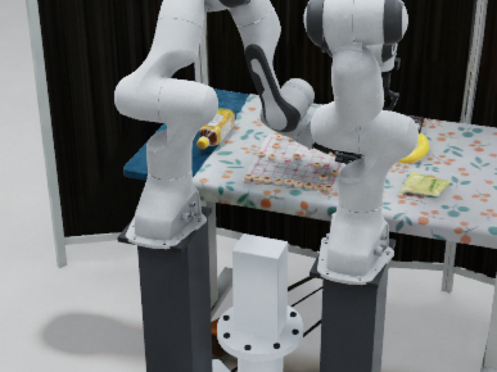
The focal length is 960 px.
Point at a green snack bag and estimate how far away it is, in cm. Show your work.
Position in the image: (427, 185)
Edges: (404, 183), (448, 184)
Size in the image = √((448 − 404)² + (184 − 183)²) = 44 px
Physical size ≈ 12.3 cm
Depth = focal length × physical size / size in the image = 960 × 12.3 / 44 = 268.4 cm
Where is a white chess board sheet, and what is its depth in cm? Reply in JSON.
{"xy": [298, 171], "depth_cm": 277.5}
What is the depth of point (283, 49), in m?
3.22
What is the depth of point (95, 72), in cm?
326.7
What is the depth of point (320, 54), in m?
3.18
